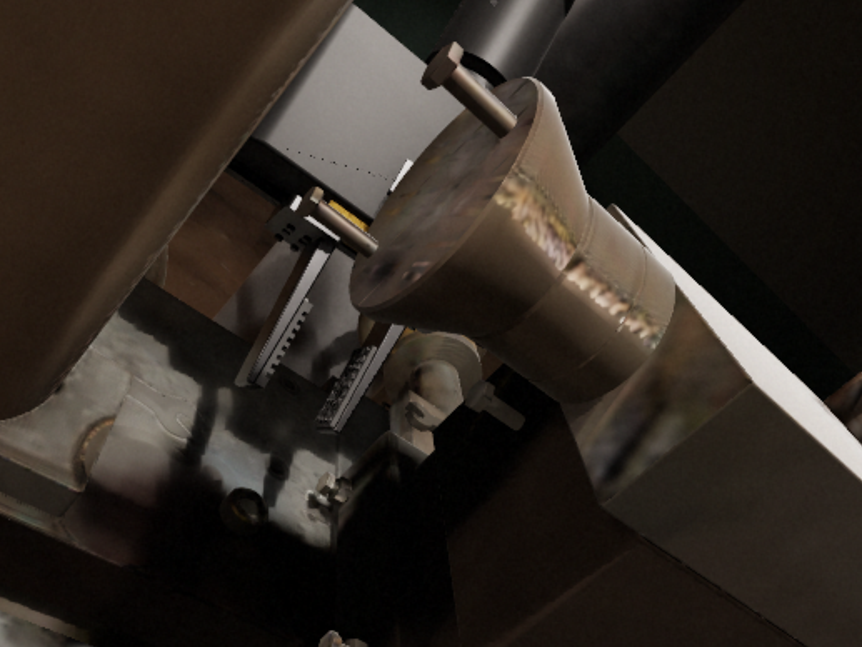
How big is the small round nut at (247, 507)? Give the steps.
Physical size: about 1.9 cm
Opposite edges: (226, 528), (260, 495)
Size in the image = sqrt((260 - 226)^2 + (528 - 495)^2) = 47 px
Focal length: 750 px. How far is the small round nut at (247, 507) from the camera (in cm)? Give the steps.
Distance from the camera = focal length * physical size / size in the image = 750 * 1.9 / 47 = 30.3 cm
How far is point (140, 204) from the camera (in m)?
0.213
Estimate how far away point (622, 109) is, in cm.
64.0
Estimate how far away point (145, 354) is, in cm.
34.4
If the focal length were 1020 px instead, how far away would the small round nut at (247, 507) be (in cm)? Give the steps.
Distance from the camera = focal length * physical size / size in the image = 1020 * 1.9 / 47 = 41.2 cm
